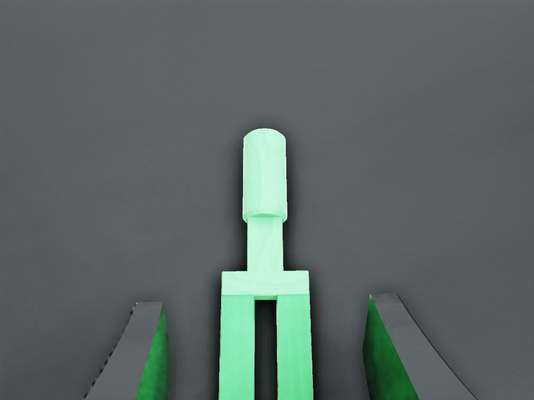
Along the approach direction, how far is the green two-pronged fork past the fingertips?

50 mm.

how far left or right do the fingers have to go to be in line with the green two-pronged fork

Right 1 mm.

What's the approach distance from the fingertips to the spot at (196, 138)?

73 mm.

How far does the hand have to reach forward to get level with the spot at (522, 63)?

101 mm.

